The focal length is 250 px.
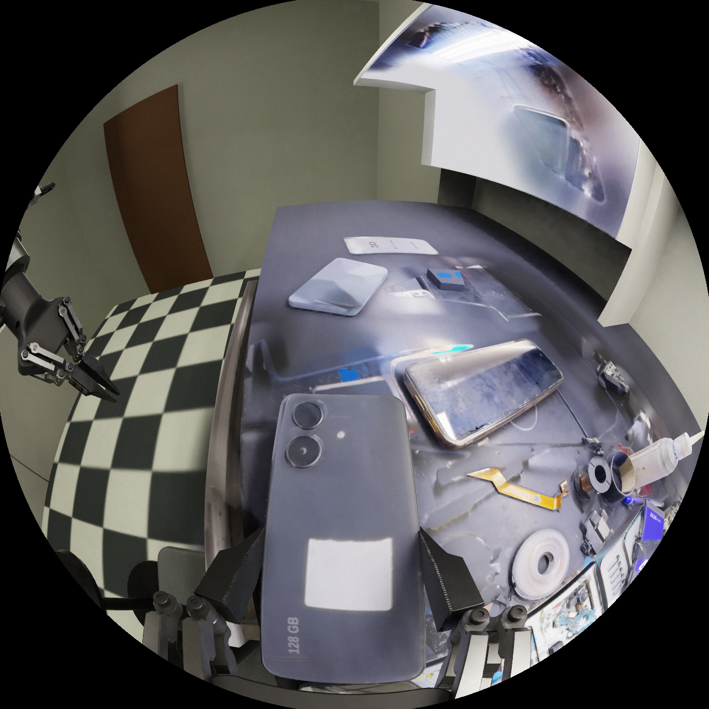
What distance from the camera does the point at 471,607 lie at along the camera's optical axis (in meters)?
0.044

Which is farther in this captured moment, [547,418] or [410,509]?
[547,418]

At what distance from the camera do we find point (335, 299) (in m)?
0.271

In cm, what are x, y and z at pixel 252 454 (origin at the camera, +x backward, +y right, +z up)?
(-15.6, -7.3, -7.1)

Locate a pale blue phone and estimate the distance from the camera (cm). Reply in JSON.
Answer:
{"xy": [334, 287], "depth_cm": 28.9}

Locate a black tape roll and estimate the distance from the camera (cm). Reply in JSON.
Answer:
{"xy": [612, 459], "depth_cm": 11.4}

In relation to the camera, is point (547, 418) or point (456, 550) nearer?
point (456, 550)

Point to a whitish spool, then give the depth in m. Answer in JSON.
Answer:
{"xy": [538, 543], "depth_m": 0.096}

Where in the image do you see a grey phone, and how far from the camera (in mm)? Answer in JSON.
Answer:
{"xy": [325, 505], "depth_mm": 107}

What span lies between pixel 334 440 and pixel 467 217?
31.80 inches

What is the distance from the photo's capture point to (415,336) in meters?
0.244

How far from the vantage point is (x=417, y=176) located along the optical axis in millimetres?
1139

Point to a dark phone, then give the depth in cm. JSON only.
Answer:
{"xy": [523, 374], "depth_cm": 19.1}

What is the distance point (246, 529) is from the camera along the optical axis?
119mm

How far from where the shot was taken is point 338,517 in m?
0.103

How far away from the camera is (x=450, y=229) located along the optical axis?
0.528 m

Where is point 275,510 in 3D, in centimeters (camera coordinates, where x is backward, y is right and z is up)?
(-10.3, -4.0, -7.9)

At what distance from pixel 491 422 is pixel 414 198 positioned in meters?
1.490

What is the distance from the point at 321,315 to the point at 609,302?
47.1 cm

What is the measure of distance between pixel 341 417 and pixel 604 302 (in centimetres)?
61.9

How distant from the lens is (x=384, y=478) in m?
0.118

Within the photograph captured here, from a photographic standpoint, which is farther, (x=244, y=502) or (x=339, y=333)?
(x=339, y=333)
